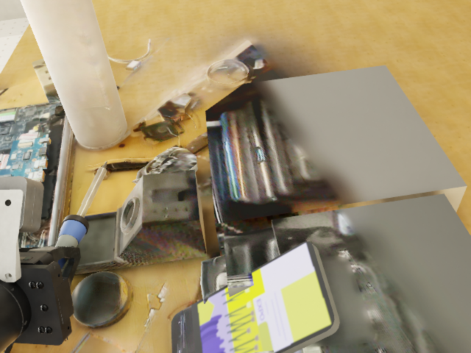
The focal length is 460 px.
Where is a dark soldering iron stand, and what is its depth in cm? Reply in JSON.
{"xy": [152, 212], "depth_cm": 45.8}
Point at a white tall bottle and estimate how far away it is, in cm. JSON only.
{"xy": [67, 67], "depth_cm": 54.1}
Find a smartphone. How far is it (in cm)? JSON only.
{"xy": [285, 284], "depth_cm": 37.6}
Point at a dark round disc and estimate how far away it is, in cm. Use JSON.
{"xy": [105, 287], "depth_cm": 45.6}
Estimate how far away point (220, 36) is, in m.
0.824
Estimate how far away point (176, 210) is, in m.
0.459
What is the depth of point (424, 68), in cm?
71.1
